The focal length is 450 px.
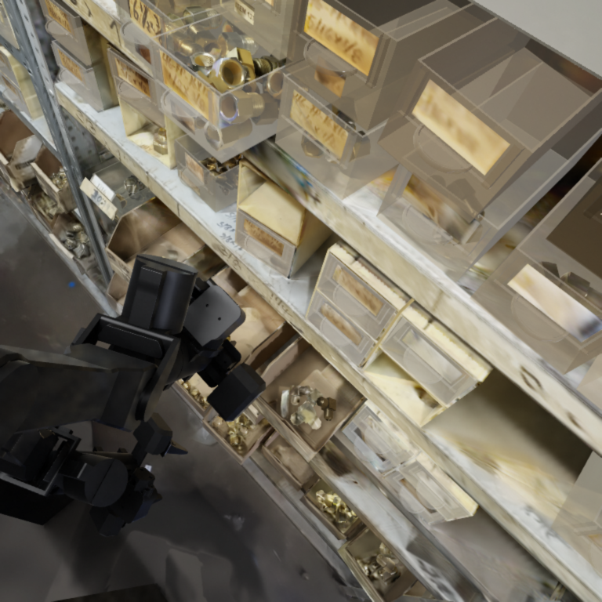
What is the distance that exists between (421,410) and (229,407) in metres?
0.215

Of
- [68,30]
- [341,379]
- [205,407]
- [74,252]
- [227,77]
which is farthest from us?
[74,252]

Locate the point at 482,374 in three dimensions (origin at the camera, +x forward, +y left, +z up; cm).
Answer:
(38.8, -15.6, -6.3)

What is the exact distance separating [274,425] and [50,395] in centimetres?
47.8

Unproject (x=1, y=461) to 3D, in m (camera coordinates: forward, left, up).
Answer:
(0.532, 0.352, -0.189)

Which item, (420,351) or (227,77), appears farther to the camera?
(420,351)

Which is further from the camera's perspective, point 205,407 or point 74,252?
point 74,252

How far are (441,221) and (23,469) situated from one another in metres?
0.545

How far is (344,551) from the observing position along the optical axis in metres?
0.928

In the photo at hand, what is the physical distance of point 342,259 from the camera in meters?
0.428

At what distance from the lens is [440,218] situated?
1.060 feet

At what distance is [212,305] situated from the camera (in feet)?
1.587

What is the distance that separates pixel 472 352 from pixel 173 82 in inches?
13.15

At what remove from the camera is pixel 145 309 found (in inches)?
15.35

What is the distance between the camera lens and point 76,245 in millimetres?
1199

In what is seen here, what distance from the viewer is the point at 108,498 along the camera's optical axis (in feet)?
1.853

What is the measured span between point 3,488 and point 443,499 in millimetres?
986

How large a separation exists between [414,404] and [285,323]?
0.233 m

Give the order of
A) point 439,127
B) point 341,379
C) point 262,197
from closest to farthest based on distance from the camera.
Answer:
point 439,127
point 262,197
point 341,379

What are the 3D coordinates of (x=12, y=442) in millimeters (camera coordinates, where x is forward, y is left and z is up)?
(423, 271, -133)

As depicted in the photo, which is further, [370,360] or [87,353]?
[370,360]

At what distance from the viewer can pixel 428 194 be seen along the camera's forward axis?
1.046ft

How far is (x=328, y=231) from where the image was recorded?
1.962 feet
